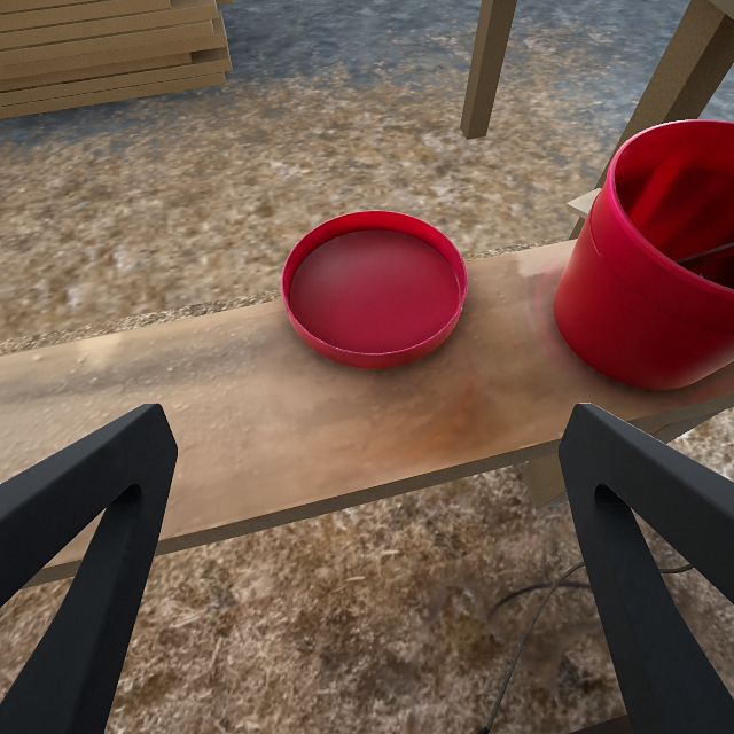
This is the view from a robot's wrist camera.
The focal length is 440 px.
- required lateral move for the spot at pixel column 436, row 275: right
- the red plastic lid seen at column 381, row 288 distance from fingertips: 21.9 centimetres
- lateral gap from the jaws to the spot at pixel column 732, row 226: right by 21.1 centimetres
- fingertip distance (the spot at pixel column 410, row 479): 16.6 centimetres
- the spot at pixel column 436, row 275 range from camera: 30.2 centimetres
- depth reading for the spot at pixel column 732, row 226: 25.6 centimetres
